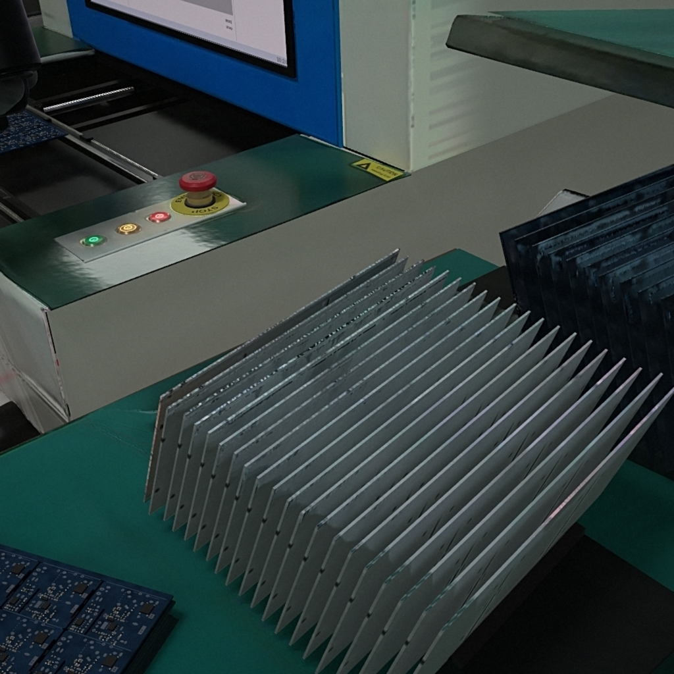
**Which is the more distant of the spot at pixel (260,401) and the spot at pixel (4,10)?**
the spot at pixel (4,10)

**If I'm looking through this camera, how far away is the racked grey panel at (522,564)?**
roughly 532 millimeters

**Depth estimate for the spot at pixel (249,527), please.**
roughly 571 millimeters

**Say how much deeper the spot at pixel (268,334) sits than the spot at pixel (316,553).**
roughly 131 millimeters

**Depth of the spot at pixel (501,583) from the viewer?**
roughly 507 millimeters

